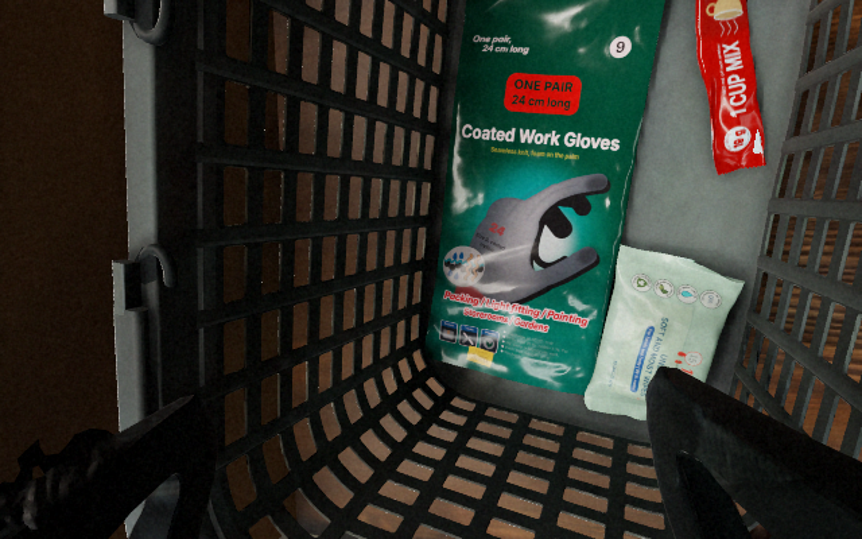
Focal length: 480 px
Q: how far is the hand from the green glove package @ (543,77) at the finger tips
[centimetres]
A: 31.4 centimetres.
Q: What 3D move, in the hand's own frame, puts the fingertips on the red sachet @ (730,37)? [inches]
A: Right: 7.7 inches, up: 2.4 inches, forward: 10.4 inches.
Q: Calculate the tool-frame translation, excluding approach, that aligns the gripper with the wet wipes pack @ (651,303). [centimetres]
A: Right: 15.5 centimetres, down: 10.2 centimetres.
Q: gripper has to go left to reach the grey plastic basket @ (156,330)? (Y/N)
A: Y.
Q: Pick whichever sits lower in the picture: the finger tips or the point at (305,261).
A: The finger tips.
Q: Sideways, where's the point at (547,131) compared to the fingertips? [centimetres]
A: Right: 9.0 centimetres.
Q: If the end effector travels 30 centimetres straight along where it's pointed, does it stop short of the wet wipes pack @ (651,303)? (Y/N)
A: N.
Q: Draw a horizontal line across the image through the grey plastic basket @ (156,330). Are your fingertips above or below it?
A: Below.
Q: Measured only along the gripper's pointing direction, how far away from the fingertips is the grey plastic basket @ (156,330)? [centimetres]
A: 9.1 centimetres.
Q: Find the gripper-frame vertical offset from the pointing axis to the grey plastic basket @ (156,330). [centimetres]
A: Down: 4.3 centimetres.
